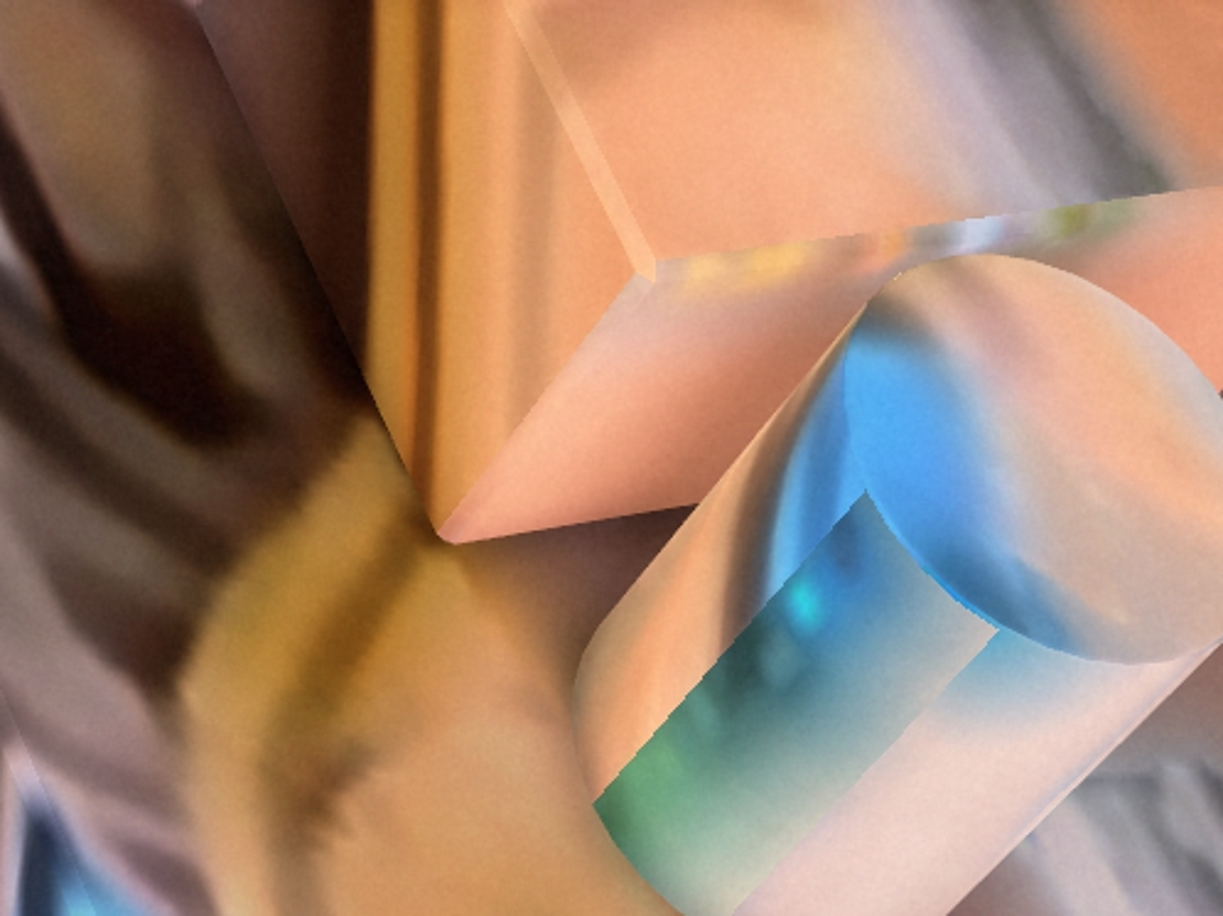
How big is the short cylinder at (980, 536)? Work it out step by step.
Actual size ≈ 10.2 cm
Edges: (640, 876), (1173, 344)
Apparent size = √((1173 - 640)² + (876 - 344)²) = 753 px
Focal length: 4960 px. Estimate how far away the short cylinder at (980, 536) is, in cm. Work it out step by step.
Depth = focal length × actual size / apparent size = 4960 × 10.2 / 753 = 67.2 cm
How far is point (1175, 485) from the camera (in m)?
0.646
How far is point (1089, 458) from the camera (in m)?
0.642
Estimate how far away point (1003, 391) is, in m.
0.642
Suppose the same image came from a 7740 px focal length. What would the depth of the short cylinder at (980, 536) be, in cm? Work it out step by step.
Depth = focal length × actual size / apparent size = 7740 × 10.2 / 753 = 104.8 cm
